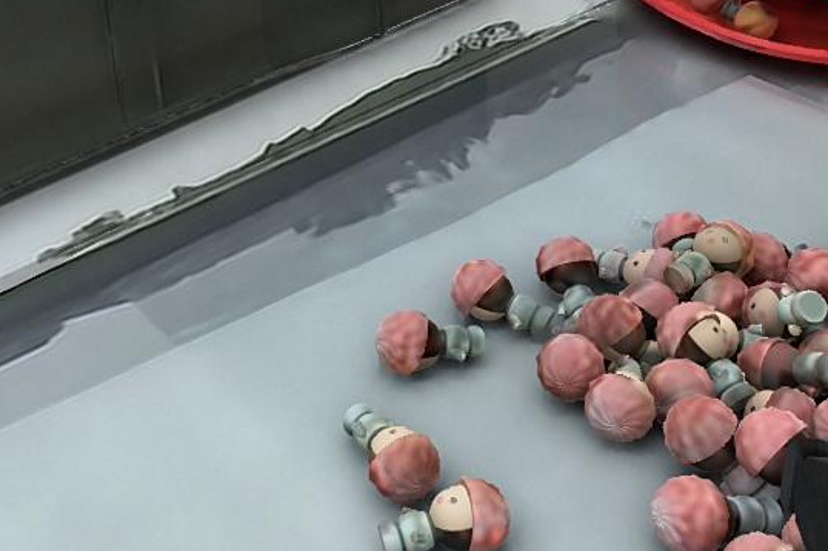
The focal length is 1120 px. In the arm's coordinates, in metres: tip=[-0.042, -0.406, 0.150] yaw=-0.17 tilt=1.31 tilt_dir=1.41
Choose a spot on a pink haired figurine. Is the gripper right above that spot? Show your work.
Pink haired figurine: at (411, 468)
Spot straight below the gripper: below the image
Error right in the image ≈ 0.024 m
Error up in the image ≈ 0.143 m
Image right, in the arm's axes = (cos(yaw), sin(yaw)) = (cos(-0.17), sin(-0.17)) = (0.986, -0.169)
Image up, in the arm's axes = (-sin(yaw), cos(yaw)) = (0.169, 0.986)
Move = error right × image right + error up × image up = 0.024 × (0.986, -0.169) + 0.143 × (0.169, 0.986) = (0.048, 0.137) m
Goal = tip + move = (-0.042, -0.406) + (0.048, 0.137) = (0.006, -0.269) m
Length of the move = √(0.048² + 0.137²) = 0.145 m
Lined up (within 0.02 m)? 0.145 ≥ 0.02, so no
